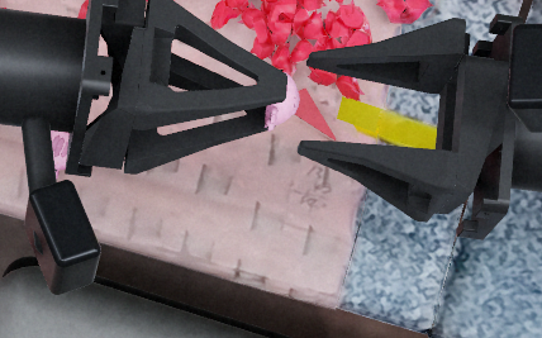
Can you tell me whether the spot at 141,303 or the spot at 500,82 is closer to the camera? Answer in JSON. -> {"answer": "spot at 500,82"}
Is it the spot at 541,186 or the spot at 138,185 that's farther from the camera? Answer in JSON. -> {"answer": "spot at 138,185"}
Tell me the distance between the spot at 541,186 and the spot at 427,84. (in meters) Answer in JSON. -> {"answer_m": 0.08}
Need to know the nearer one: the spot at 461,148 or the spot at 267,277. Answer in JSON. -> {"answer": "spot at 461,148"}
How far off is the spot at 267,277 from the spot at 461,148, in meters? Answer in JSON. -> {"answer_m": 0.27}
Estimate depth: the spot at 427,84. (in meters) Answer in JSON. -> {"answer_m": 1.25}
